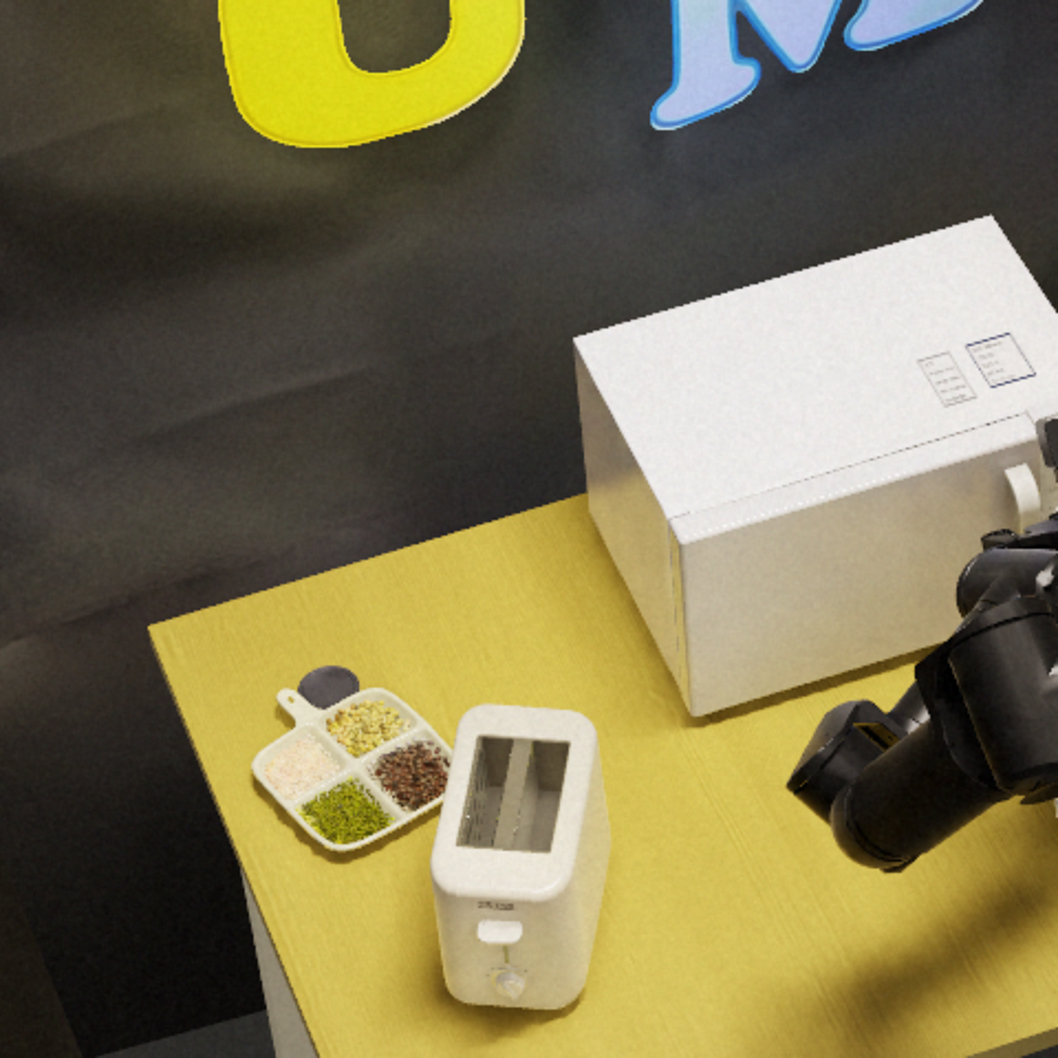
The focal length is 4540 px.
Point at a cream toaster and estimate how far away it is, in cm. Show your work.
Position in the image: (501, 776)
Opposite edges: (508, 1006), (531, 707)
Apparent size = sqrt((531 - 508)^2 + (1006 - 707)^2) = 300 px
Actual size ≈ 26.8 cm
Depth = focal length * actual size / apparent size = 4540 * 26.8 / 300 = 405.6 cm
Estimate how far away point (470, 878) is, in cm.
393.4
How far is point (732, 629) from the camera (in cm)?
417.3
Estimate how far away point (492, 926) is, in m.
3.941
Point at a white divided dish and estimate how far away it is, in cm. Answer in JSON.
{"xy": [314, 768], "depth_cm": 425.6}
